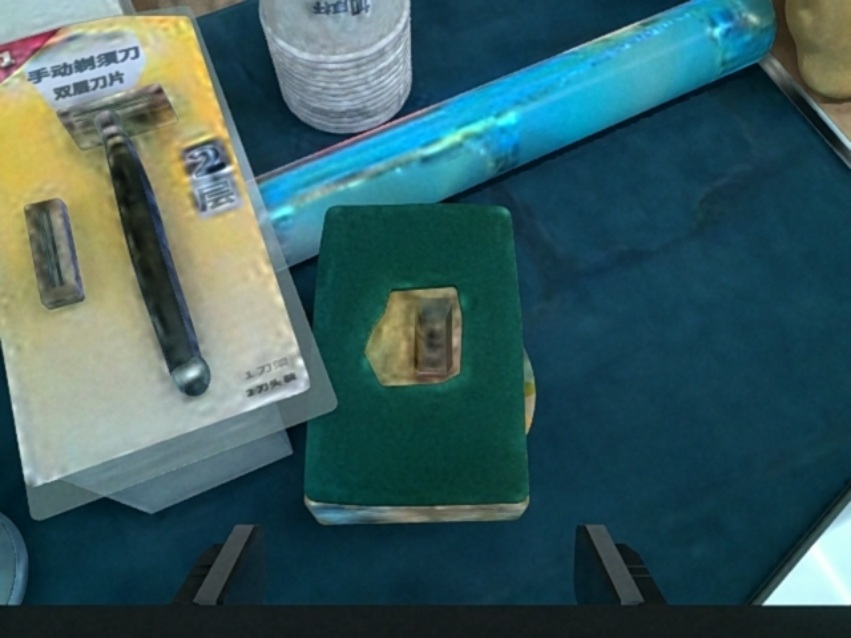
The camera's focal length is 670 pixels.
hand lateral shift for the stacked paper cups near <390, 45> (centimetres; use signs: + is right)	-1.5
the yellow razor package near <117, 241> left/right of gripper	left
the spot at <364, 59> gripper-relative location (centimetres; use signs: + is right and down and forward)	(-2.7, -15.9, 16.2)
the yellow razor package near <117, 241> z distance from camera (centimetres)	24.3
the spot at <367, 556> side-to-side offset relative to the gripper (centimetres; count right as positive)	-2.2
